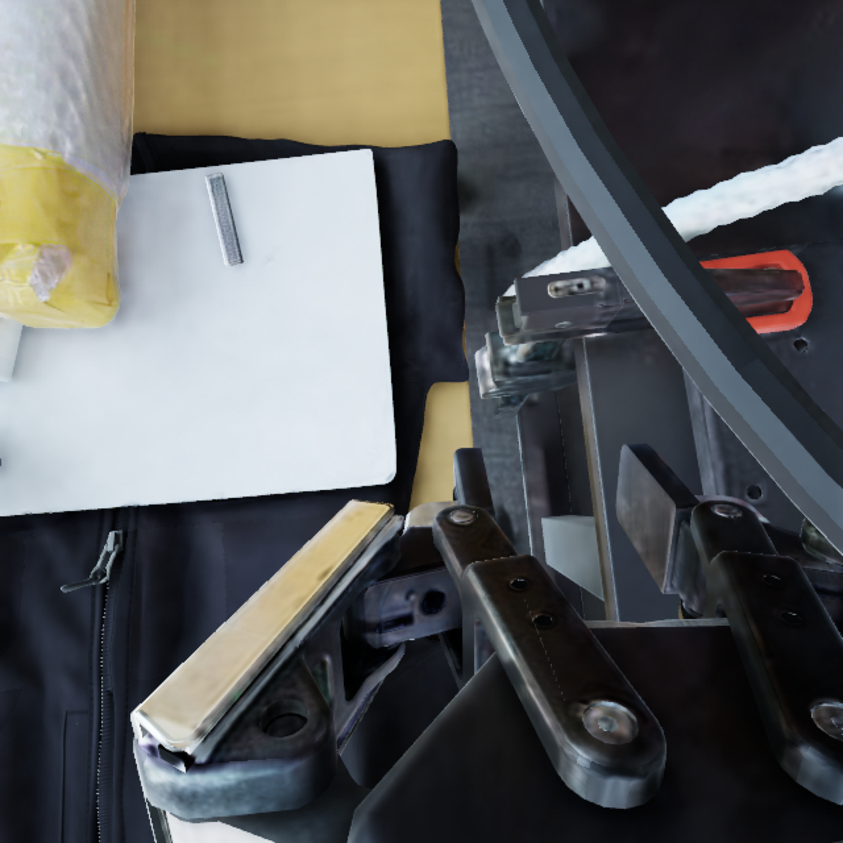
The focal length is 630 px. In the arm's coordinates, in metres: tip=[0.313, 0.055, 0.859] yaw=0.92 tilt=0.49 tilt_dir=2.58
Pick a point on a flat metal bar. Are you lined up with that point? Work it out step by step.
Flat metal bar: at (233, 258)
Where the gripper would land: (474, 503)
Offset right in the image: about -0.152 m
Offset up in the image: about 0.138 m
Image right, in the arm's axes = (cos(yaw), sin(yaw)) = (cos(0.92), sin(0.92)) = (0.606, 0.796)
Image up, in the arm's axes = (-sin(yaw), cos(yaw)) = (-0.796, 0.606)
Move = offset right * image right + offset up * image up = -0.152 * (0.606, 0.796) + 0.138 * (-0.796, 0.606) = (-0.202, -0.037) m
Target = tip + move = (0.313, 0.055) + (-0.202, -0.037) = (0.111, 0.018) m
Length of the move = sqrt((-0.202)^2 + (-0.037)^2) = 0.205 m
Lined up (within 0.02 m)? 0.205 >= 0.02, so no
